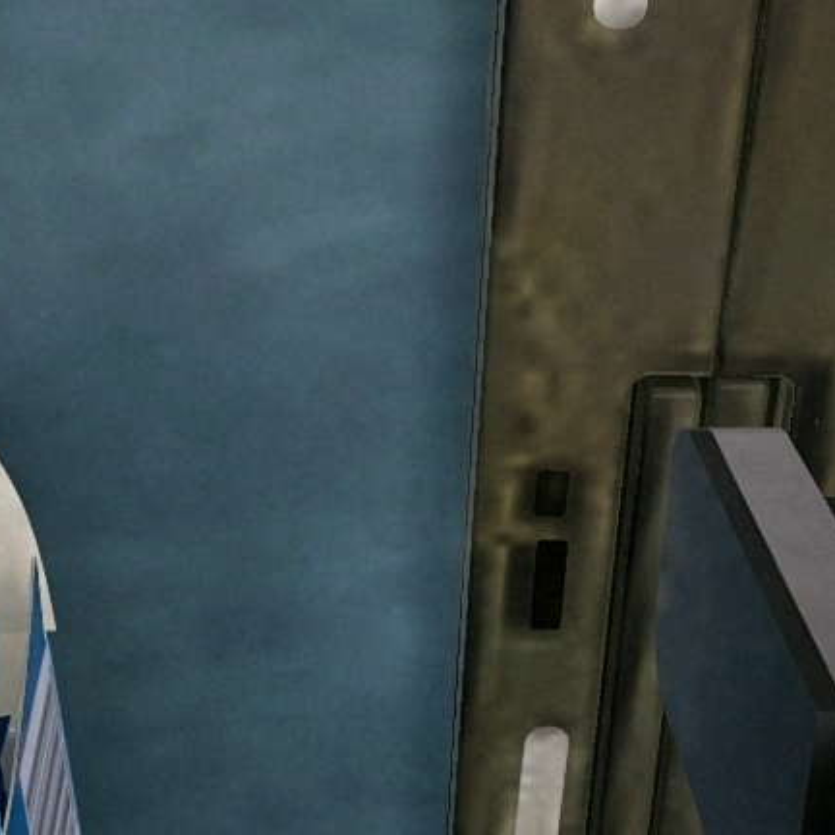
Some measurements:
Operator: You're trying to reach point x=629, y=134. Move left or right?
Robot: right
Operator: how far point x=517, y=723 from gripper fingers
Give it in cm. A rough figure will do.
Robot: 11
Operator: How far must I push the gripper forward so the fingertips line up with point x=629, y=134 (cm)? A rough figure will do.
Robot: 8
